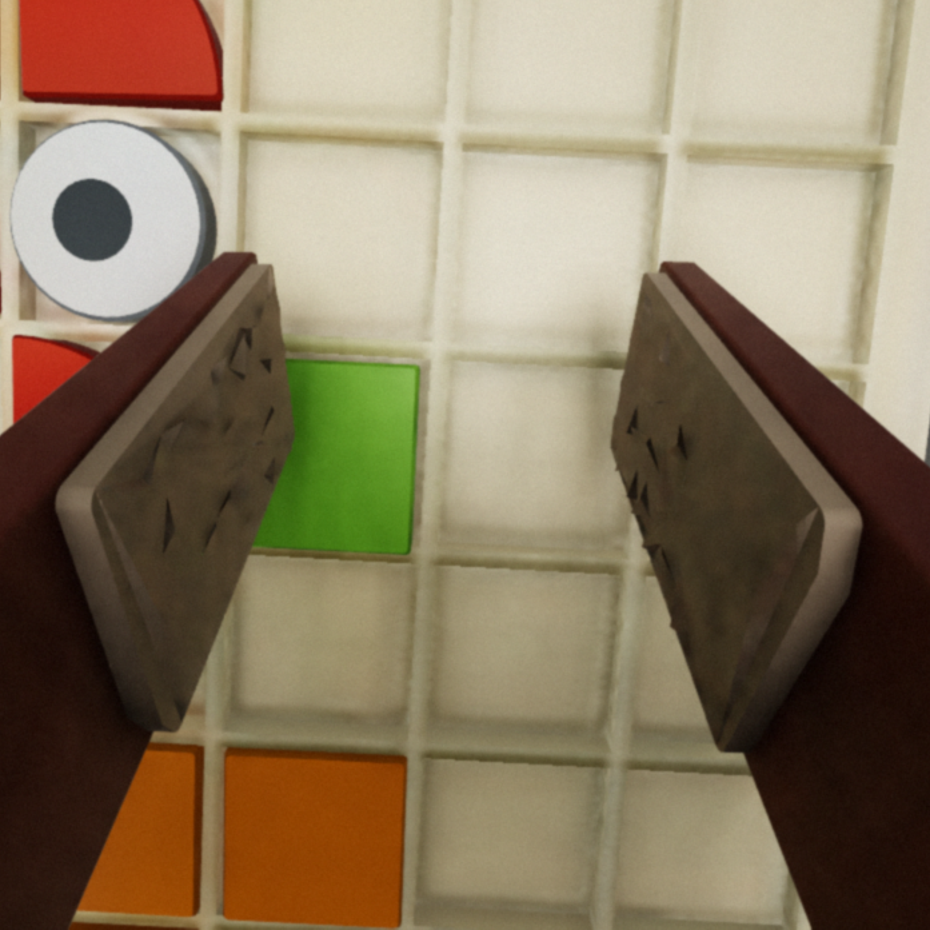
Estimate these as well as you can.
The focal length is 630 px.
the white eye tile seen at [152, 226] camera distance (centimetres) = 8.2
width across the orange square tile seen at [296, 813] (centimetres) = 2.6
the orange square tile seen at [296, 813] camera distance (centimetres) = 8.9
